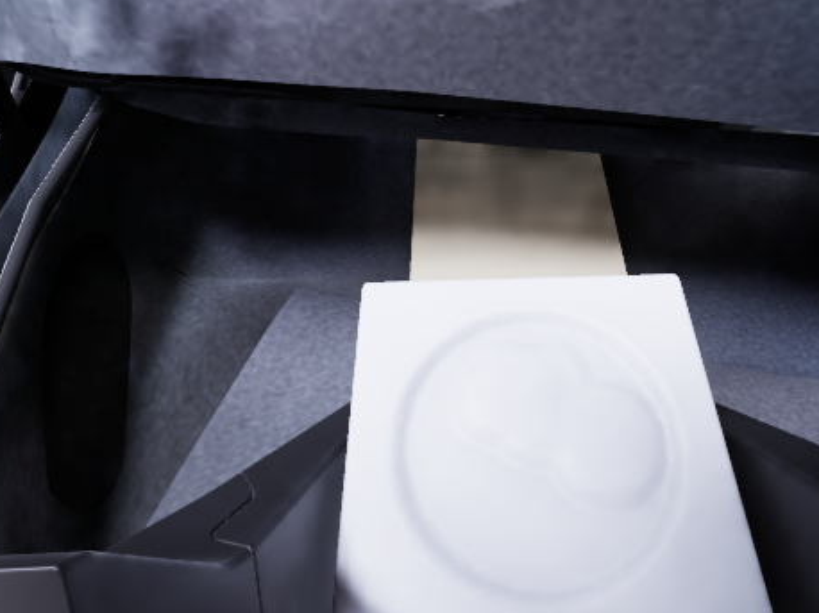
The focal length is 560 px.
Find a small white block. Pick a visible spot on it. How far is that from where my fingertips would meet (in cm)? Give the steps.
Where the fingertips would meet: at (508, 419), depth ≈ 10.9 cm
Small white block: at (480, 549), depth ≈ 7.1 cm
Forward = object depth - fingertip depth = 7.1 - 10.9 = -3.8 cm
Right of the fingertips ≈ -0.5 cm
Down from the fingertips ≈ 0.6 cm
Straight-line distance = √(forward² + right² + down²) = √((-3.8)² + (-0.5)² + 0.6²) = 3.9 cm
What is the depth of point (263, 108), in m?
0.179
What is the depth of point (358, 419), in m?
0.078
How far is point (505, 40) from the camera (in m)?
0.126
